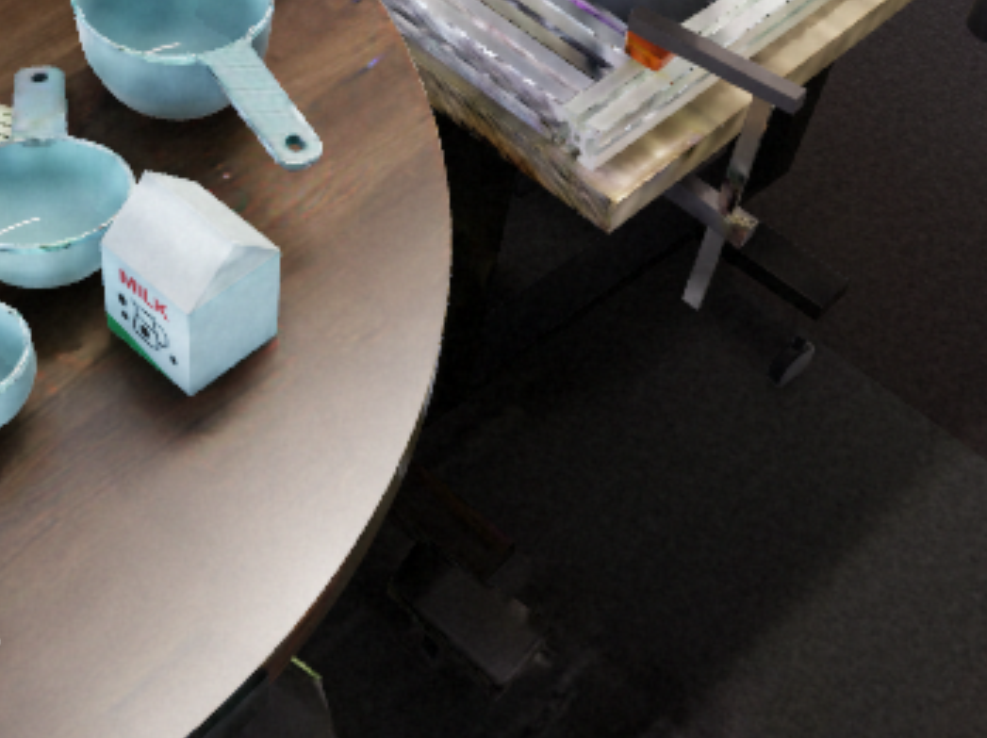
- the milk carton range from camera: 61.1 cm.
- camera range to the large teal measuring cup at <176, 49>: 75.7 cm.
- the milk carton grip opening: 8.3 cm.
